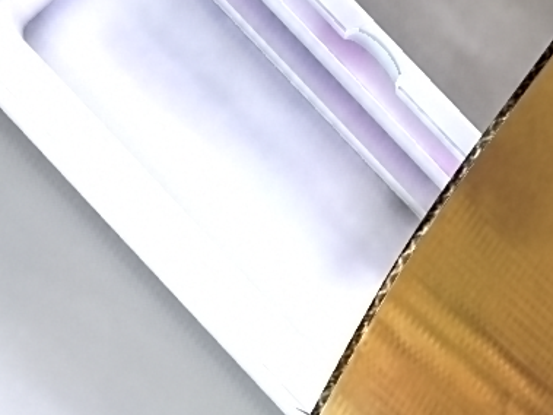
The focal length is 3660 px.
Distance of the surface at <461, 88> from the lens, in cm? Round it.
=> 116cm
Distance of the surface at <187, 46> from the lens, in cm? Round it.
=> 115cm
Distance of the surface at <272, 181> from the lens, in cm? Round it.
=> 115cm
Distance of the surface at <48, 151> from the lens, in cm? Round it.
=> 114cm
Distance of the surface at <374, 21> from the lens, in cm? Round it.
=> 116cm
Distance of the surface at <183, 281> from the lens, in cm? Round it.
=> 110cm
